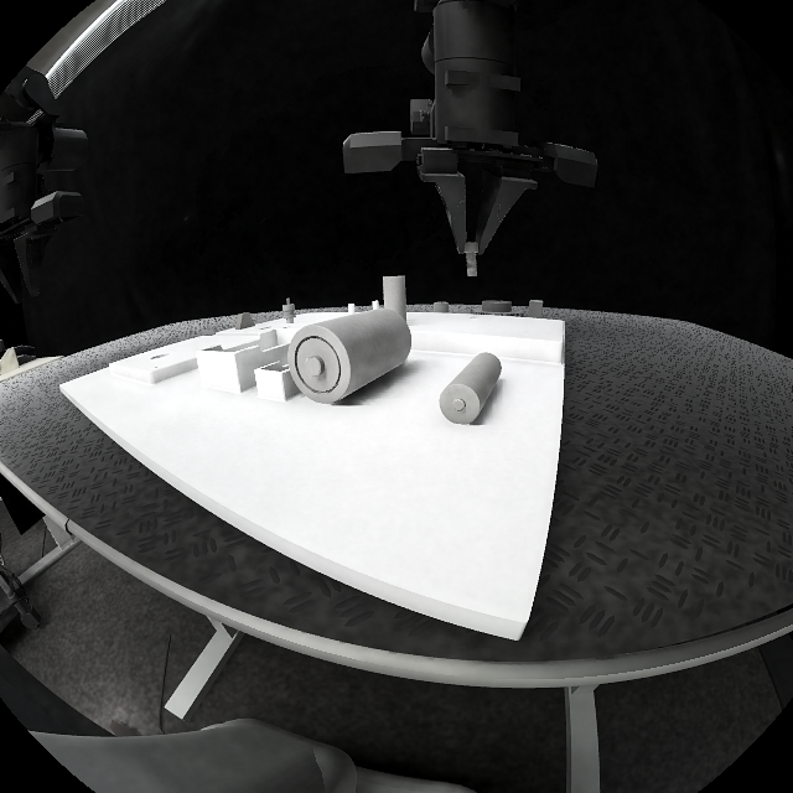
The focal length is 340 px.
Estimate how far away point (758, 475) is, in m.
0.072
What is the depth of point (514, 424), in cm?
11.3
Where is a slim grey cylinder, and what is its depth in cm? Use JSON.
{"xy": [472, 388], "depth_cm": 11.0}
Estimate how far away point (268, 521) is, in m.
0.071
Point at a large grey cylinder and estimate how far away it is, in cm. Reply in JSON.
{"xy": [326, 353], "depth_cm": 13.0}
